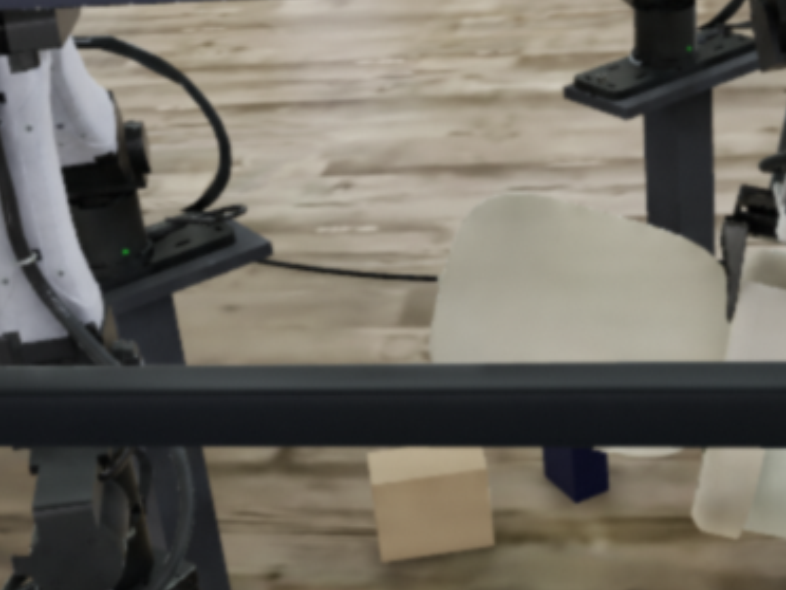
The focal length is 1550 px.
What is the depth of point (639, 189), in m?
2.224
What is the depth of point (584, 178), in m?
2.275
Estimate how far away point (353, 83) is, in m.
2.734
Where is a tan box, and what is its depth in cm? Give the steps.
Pixel: (436, 491)
Edges: (374, 507), (489, 492)
Apparent size = √((489 - 374)² + (507 - 492)²) = 116 px
Actual size ≈ 11.1 cm
Depth = focal length · actual size / apparent size = 1550 · 11.1 / 116 = 148.3 cm
